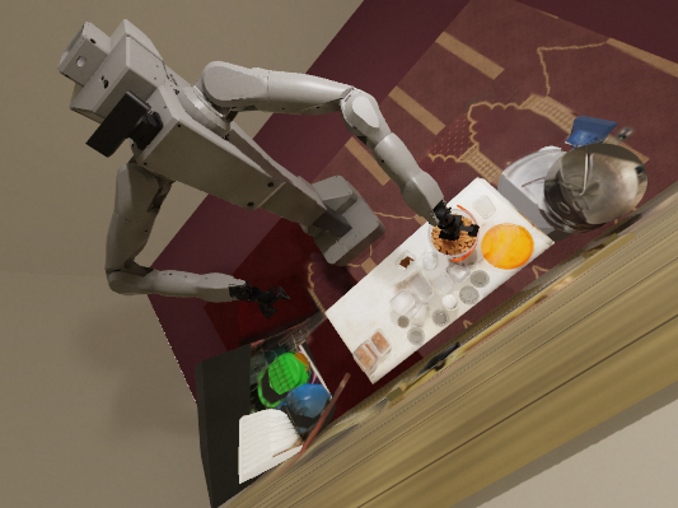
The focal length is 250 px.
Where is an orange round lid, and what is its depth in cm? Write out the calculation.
Position in the image: (495, 250)
Edges: (507, 223), (507, 269)
Size in pixels = 269 - 223 = 46 px
Physical size ≈ 20.8 cm
Depth = focal length * physical size / size in pixels = 250 * 20.8 / 46 = 113.0 cm
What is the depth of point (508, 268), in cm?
110.5
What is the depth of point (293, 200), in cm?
127.6
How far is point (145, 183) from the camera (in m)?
0.840
